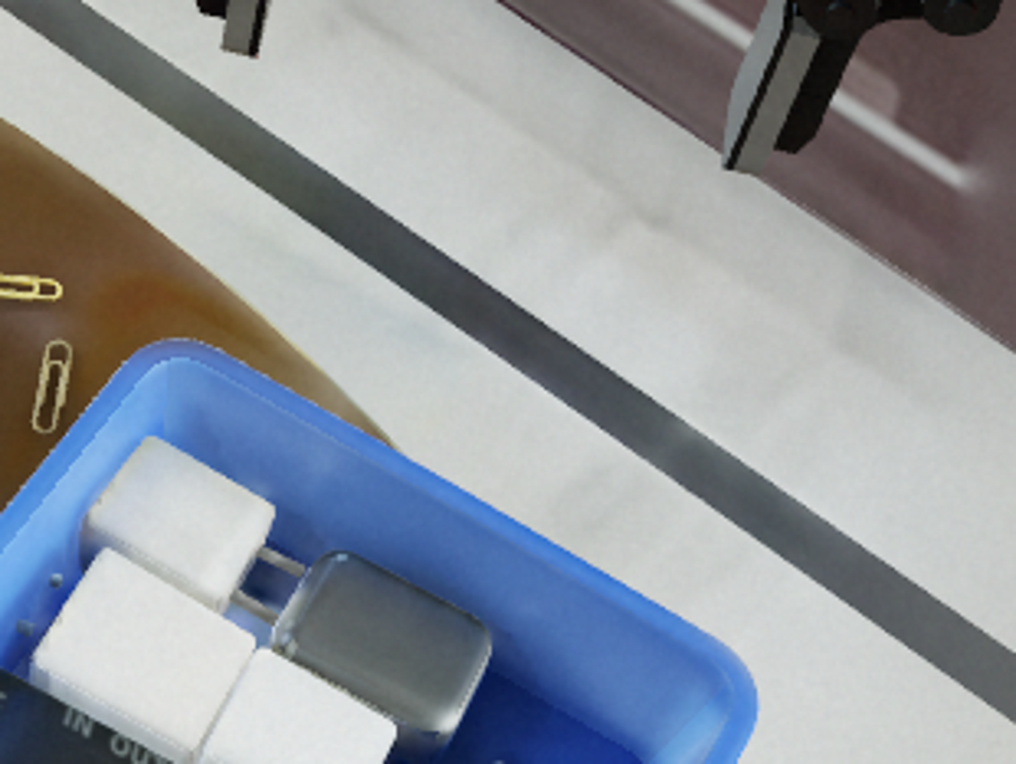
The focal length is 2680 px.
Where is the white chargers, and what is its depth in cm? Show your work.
Pixel: (152, 683)
Edges: (107, 724), (181, 593)
Span in the image = √((181 - 107)² + (724 - 593)²) = 150 px
Real span ≈ 4.4 cm
Distance = focal length · real span / span in the image = 2680 · 4.4 / 150 = 78.6 cm
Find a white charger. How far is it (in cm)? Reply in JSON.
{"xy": [319, 752], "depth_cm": 73.3}
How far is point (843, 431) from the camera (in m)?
1.815
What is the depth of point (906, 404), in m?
1.835
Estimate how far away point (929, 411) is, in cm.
183.5
